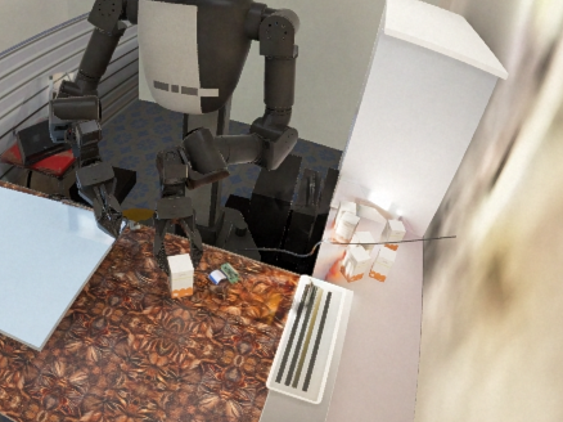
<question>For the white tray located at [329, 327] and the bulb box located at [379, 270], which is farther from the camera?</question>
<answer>The bulb box.</answer>
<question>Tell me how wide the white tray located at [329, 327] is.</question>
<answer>Around 12.4 centimeters.</answer>
